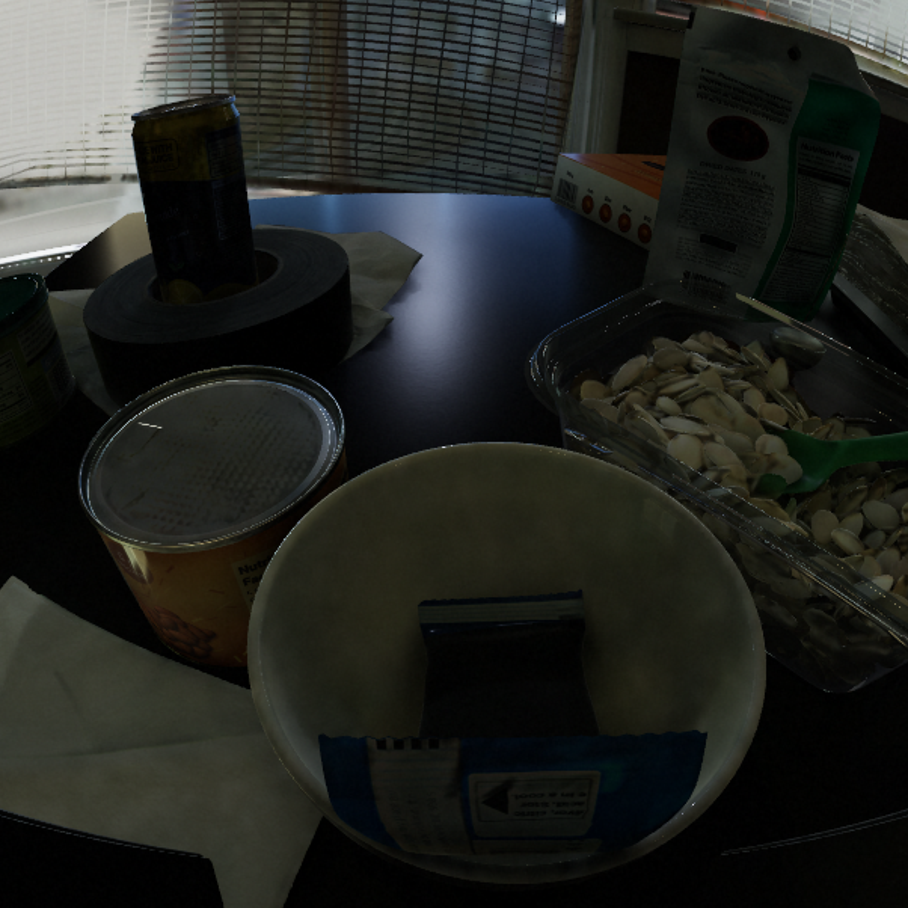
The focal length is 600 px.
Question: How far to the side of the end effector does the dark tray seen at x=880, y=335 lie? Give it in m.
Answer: Right: 0.272 m.

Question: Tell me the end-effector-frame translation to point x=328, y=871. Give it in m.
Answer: Left: 0.035 m, down: 0.051 m and forward: 0.060 m.

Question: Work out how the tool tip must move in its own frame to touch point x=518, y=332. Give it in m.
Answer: Right: 0.036 m, up: 0.123 m and forward: 0.292 m.

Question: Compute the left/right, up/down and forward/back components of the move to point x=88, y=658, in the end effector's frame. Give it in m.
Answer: Left: 0.129 m, down: 0.011 m and forward: 0.104 m.

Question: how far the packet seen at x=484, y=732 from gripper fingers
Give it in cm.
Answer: 5.5 cm.

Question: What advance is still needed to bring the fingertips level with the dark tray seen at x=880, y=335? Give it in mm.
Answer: 253 mm.

